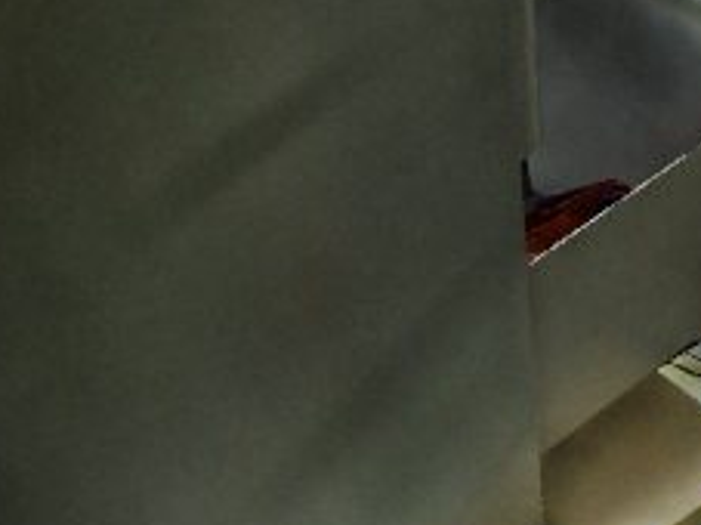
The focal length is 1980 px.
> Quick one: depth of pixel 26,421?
About 1039mm.
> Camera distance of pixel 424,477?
About 1317mm.
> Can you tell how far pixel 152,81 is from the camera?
About 984mm.
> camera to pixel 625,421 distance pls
About 1526mm.
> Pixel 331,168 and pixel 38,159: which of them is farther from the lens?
Pixel 331,168.
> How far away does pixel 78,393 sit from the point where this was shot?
About 1056mm.
